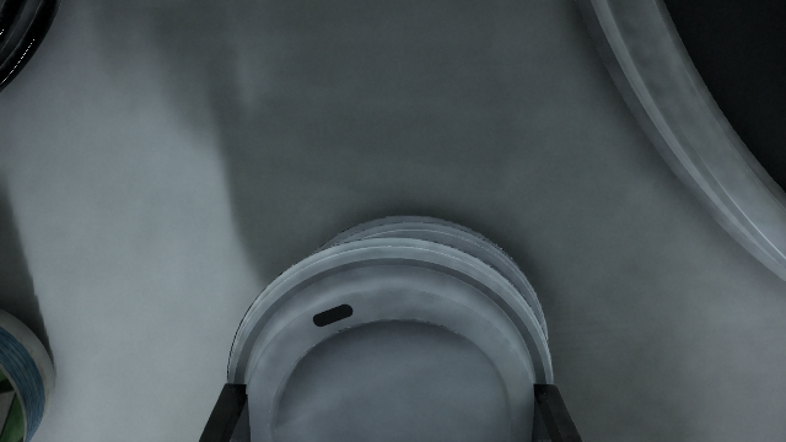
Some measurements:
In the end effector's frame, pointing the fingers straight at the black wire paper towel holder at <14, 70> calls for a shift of 11.6 centimetres to the left and 8.7 centimetres up.
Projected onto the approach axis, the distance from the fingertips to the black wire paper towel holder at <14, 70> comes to 4.4 centimetres.
